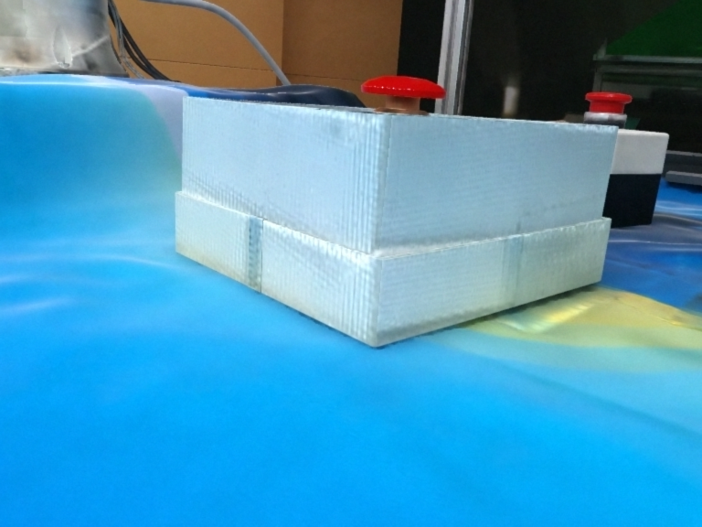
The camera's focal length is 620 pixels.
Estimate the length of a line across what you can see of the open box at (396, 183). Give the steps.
Actual size: about 19.8 cm
Opposite edges: (181, 168), (604, 199)
Size in the image = sqrt((604 - 181)^2 + (199 - 168)^2) = 424 px
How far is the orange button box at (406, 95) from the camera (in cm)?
28.6
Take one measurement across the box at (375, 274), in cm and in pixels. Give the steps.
Actual size: about 17.2 cm
Opposite edges: (202, 264), (578, 287)
Size in the image = sqrt((578 - 202)^2 + (287 - 264)^2) = 377 px
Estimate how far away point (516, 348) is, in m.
0.224
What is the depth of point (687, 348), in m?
0.234
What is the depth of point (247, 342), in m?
0.207
